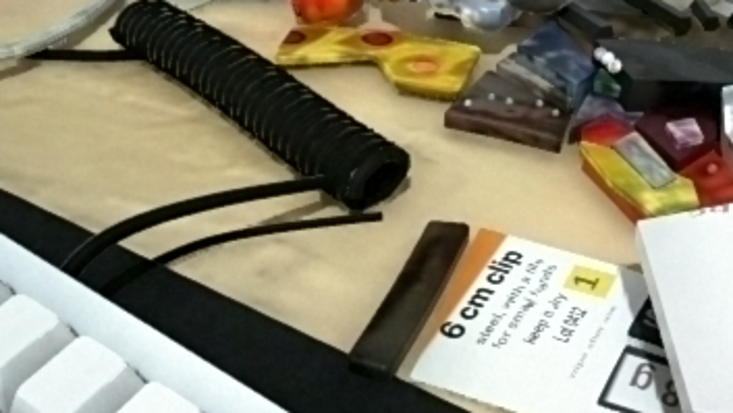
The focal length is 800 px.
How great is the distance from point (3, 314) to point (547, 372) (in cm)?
12.3

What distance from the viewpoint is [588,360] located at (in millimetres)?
206

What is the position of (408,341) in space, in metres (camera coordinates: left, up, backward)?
(-0.012, -0.035, -0.211)

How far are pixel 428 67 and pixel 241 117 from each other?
3.41 inches

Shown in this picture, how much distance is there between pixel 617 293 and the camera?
0.744ft

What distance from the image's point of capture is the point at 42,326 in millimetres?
165

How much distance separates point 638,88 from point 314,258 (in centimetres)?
14.4

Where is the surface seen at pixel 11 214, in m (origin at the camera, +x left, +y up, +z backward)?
(0.104, -0.002, -0.261)

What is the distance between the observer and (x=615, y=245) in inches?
9.97

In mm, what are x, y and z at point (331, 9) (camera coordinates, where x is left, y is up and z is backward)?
(14, 88, -360)

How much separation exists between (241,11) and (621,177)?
0.21 meters

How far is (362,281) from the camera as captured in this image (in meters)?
0.24

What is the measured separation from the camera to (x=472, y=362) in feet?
0.69

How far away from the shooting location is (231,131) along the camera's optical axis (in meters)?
0.31

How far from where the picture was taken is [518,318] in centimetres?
22.1

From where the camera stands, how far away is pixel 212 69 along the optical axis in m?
0.31
